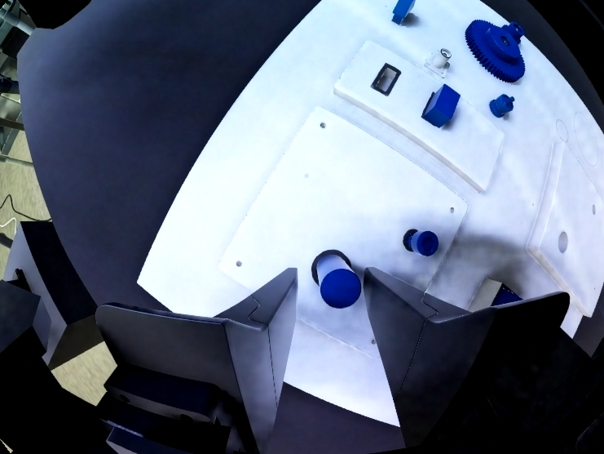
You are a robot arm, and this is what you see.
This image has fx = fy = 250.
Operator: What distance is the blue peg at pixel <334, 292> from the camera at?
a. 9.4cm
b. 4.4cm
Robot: a
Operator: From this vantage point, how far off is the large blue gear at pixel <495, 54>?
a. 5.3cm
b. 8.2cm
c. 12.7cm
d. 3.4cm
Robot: c
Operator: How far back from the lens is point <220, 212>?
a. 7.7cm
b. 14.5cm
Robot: b
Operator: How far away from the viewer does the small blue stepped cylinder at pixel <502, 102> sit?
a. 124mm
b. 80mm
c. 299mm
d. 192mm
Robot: a
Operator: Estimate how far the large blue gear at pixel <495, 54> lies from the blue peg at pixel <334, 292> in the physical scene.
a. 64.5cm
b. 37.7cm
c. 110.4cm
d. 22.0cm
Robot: d
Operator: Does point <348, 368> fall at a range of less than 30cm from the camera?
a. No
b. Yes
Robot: b
